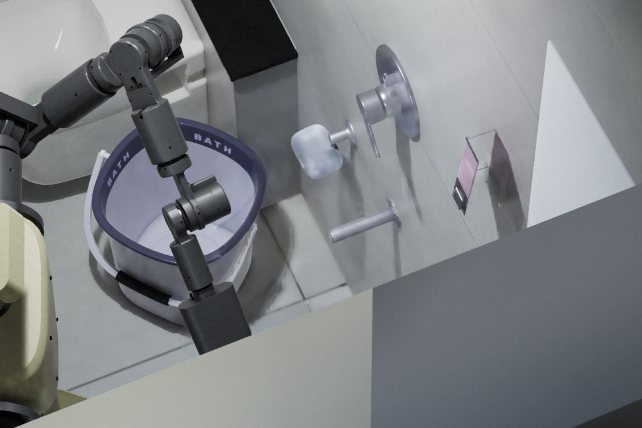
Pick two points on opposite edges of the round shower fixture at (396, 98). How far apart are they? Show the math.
True size ≈ 16.7 cm
Opposite edges: (376, 47), (412, 136)
Size in pixels = √((412 − 376)² + (136 − 47)²) = 96 px
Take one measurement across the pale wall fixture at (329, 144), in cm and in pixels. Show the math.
True size ≈ 12.4 cm
Opposite edges: (298, 160), (354, 132)
Size in pixels = √((354 − 298)² + (160 − 132)²) = 63 px
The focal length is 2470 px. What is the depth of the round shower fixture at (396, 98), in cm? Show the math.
Depth = focal length × true size / size in pixels = 2470 × 16.7 / 96 = 429.7 cm
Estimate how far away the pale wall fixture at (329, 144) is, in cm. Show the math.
Depth = focal length × true size / size in pixels = 2470 × 12.4 / 63 = 486.2 cm
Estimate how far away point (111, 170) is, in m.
5.092
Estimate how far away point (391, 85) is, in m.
4.244
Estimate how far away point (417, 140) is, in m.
4.300
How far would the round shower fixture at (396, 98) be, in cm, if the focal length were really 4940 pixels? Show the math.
Depth = focal length × true size / size in pixels = 4940 × 16.7 / 96 = 859.4 cm
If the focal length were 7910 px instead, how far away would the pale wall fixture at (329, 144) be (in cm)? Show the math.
Depth = focal length × true size / size in pixels = 7910 × 12.4 / 63 = 1556.9 cm
